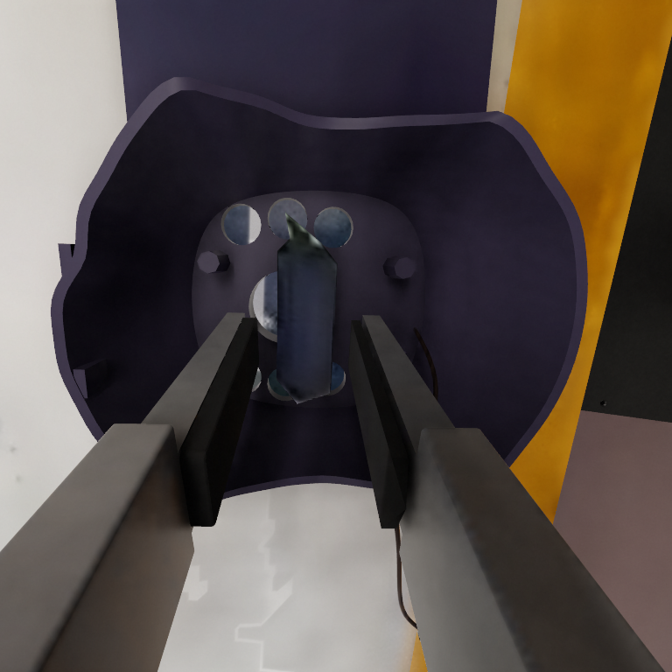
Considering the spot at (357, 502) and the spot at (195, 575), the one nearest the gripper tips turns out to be the spot at (357, 502).
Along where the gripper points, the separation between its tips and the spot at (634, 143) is 4.0 centimeters.
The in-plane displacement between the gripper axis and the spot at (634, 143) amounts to 9.7 centimeters right and 4.5 centimeters up.
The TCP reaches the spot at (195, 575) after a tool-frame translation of 4.2 centimeters left, 10.0 centimeters down and 0.8 centimeters forward.
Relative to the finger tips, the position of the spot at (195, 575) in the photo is lower.
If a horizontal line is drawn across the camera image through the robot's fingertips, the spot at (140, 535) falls below it.
